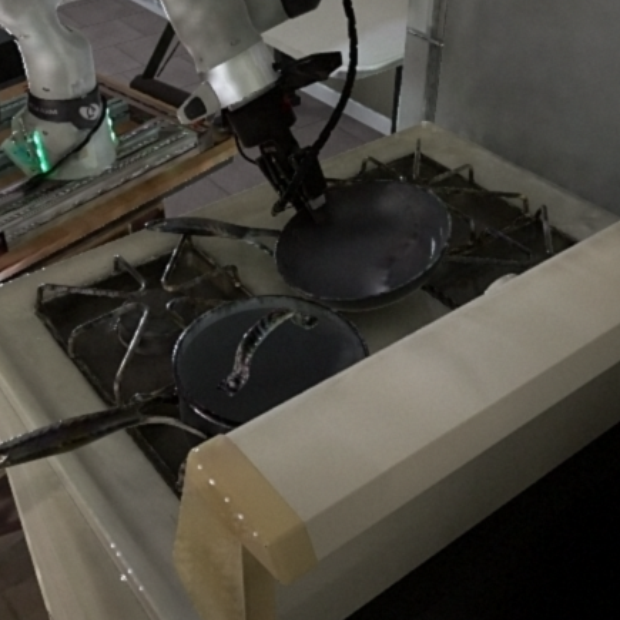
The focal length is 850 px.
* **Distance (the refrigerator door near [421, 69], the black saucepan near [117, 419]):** 88.2 cm
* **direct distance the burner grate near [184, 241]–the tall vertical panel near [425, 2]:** 55.9 cm
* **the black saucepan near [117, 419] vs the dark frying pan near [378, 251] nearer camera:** The black saucepan
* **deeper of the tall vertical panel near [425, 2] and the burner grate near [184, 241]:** The tall vertical panel
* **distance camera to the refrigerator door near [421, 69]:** 133.0 cm
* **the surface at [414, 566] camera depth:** 60.0 cm
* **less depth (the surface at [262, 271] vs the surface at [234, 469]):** The surface at [234, 469]
